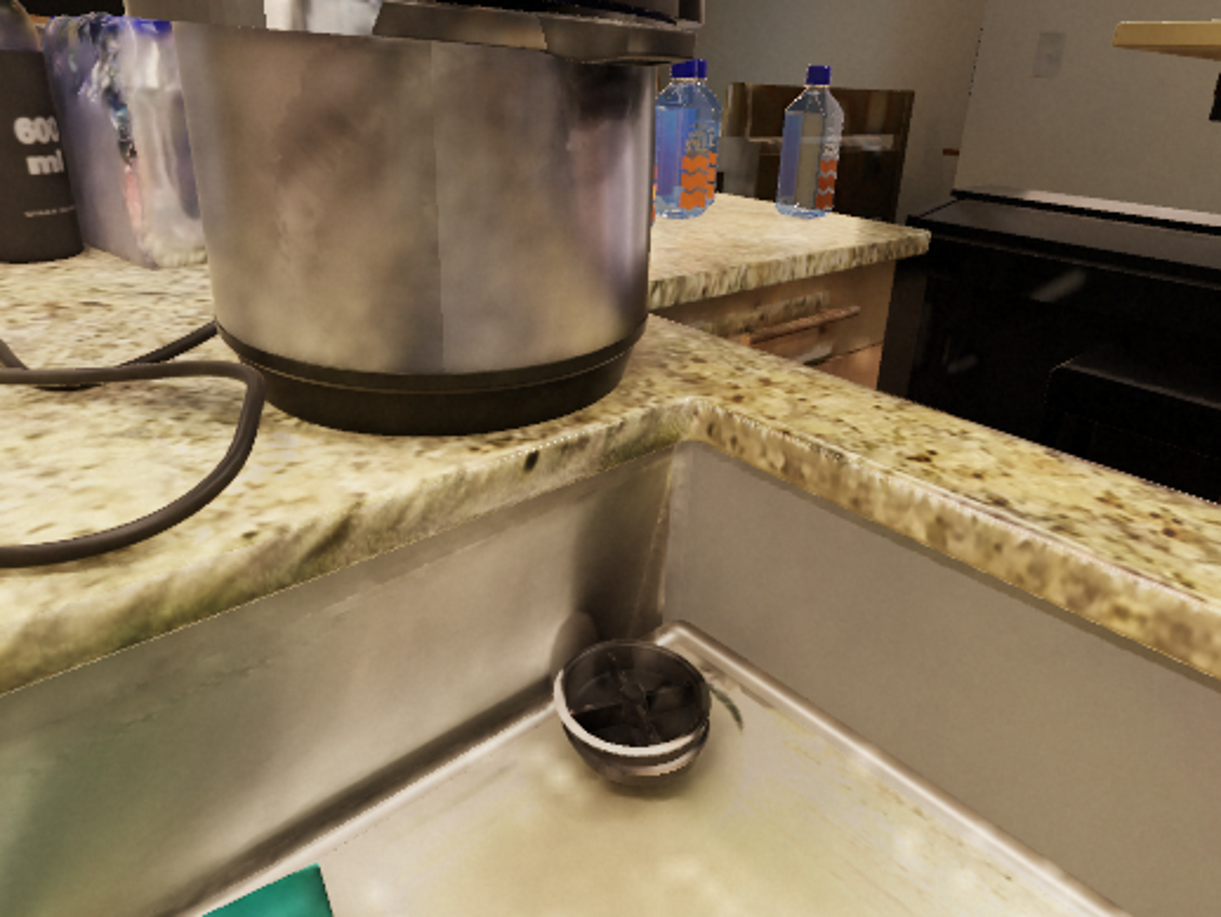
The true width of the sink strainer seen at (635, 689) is 7.5 centimetres.
